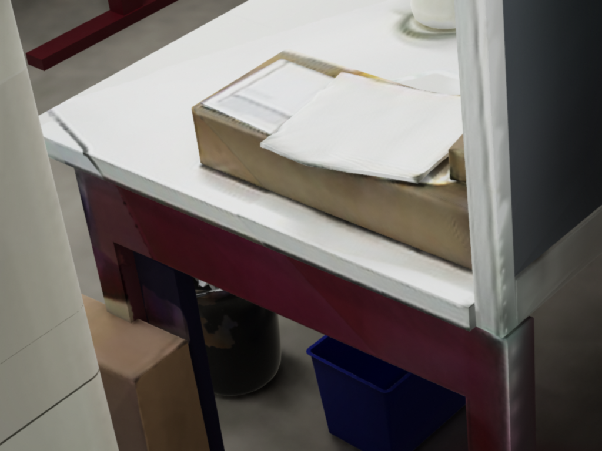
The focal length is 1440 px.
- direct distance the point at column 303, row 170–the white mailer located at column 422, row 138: 0.15 m
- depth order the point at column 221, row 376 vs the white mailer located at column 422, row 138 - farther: the point at column 221, row 376
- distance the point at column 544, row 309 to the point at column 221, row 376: 0.63 m
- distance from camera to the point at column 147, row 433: 1.99 m
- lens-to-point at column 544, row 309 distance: 2.72 m
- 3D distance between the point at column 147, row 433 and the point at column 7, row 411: 0.96 m
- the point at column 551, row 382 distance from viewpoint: 2.55 m
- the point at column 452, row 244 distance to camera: 1.59 m
